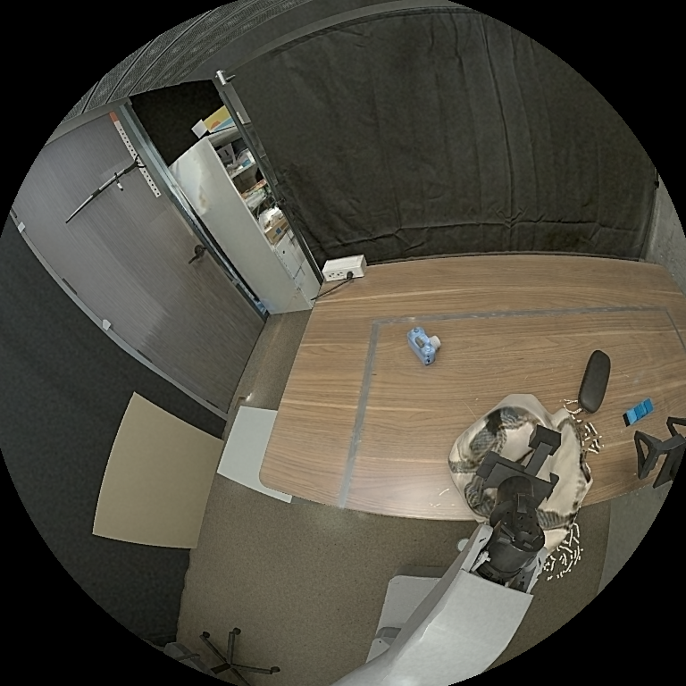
Prompt: distance camera the surface at (x=562, y=397)
Measure in cm.
Response: 36.4 cm

Prompt: which is nearer, the white power outlet box at (x=331, y=270) or the surface at (x=211, y=370)
Response: The white power outlet box at (x=331, y=270)

Prompt: Distance of the black glasses case at (x=598, y=383) from the lens? Measure in cm.
Response: 31.1 cm

Prompt: Where along the depth axis is the surface at (x=347, y=322), counting from the camera? Measure in cm.
Response: 69.3 cm

Prompt: Is it the surface at (x=86, y=330) or the surface at (x=171, y=523) that's closer to the camera?
Response: The surface at (x=86, y=330)

Prompt: How much more depth does the surface at (x=224, y=318) have than the surface at (x=453, y=370)? Measure in cm.
Response: 132.3 cm

Prompt: How much distance lies between the white power outlet box at (x=331, y=270) and the black glasses case at (x=598, y=383), point to point? Measure in cm.
Response: 81.4 cm

